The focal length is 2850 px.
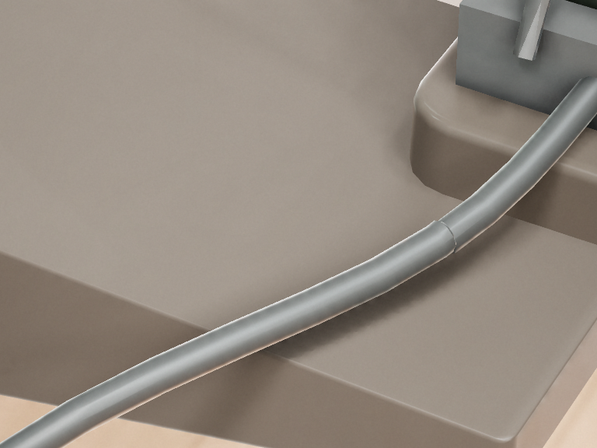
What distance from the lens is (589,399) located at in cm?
167.1

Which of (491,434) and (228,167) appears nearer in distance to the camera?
(491,434)

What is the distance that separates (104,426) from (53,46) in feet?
3.426

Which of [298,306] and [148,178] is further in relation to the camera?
[148,178]

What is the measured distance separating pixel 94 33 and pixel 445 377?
13.0cm

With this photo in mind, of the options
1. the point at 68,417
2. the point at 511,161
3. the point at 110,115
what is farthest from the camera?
the point at 110,115

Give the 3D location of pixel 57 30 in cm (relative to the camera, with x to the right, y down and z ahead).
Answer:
(-5.3, -4.2, 62.5)

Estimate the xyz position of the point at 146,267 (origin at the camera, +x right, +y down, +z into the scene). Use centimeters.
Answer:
(-3.0, 0.9, 56.7)

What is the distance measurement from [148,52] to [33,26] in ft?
0.090

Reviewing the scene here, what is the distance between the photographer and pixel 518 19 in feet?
1.858

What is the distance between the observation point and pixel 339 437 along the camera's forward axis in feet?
1.813

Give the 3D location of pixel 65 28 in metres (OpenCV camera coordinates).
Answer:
(-0.051, -0.043, 0.626)

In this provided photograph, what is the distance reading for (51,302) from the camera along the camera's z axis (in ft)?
1.876

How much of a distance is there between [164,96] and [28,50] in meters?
0.034

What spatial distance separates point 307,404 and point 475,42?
0.082 m

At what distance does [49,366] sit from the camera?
58.4 centimetres

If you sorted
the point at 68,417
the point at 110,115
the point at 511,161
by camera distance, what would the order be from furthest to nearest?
the point at 110,115
the point at 511,161
the point at 68,417

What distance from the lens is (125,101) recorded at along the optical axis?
60.7 cm

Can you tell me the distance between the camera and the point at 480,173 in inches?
22.66

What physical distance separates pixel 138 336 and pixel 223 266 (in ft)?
0.072

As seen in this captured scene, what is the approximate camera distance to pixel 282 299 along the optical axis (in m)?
0.560

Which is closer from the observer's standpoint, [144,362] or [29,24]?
[144,362]

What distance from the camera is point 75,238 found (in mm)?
573
